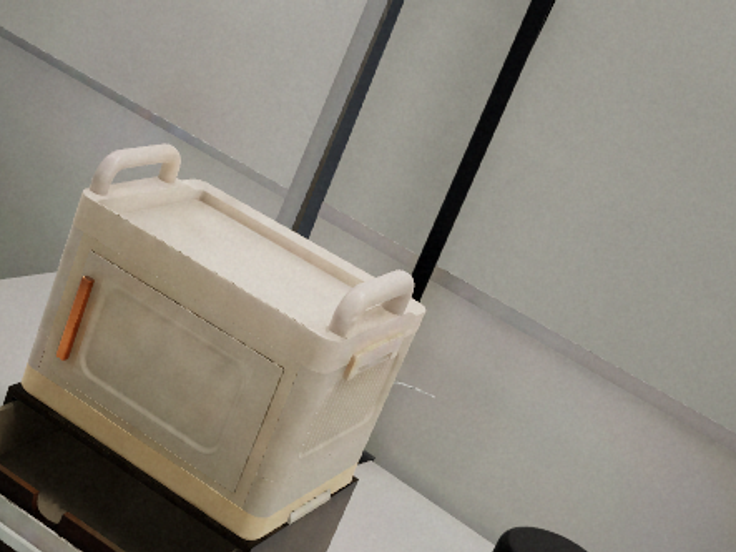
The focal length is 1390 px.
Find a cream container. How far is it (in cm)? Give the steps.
Position in the image: (205, 343)
Opposite edges: (60, 262), (371, 430)
Apparent span = √((371 − 60)² + (430 − 262)²) = 353 px
Real span ≈ 40.2 cm
Depth = focal length × real span / apparent span = 1390 × 40.2 / 353 = 158.3 cm
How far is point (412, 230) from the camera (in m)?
2.179
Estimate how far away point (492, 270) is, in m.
2.116
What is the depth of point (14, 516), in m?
1.441
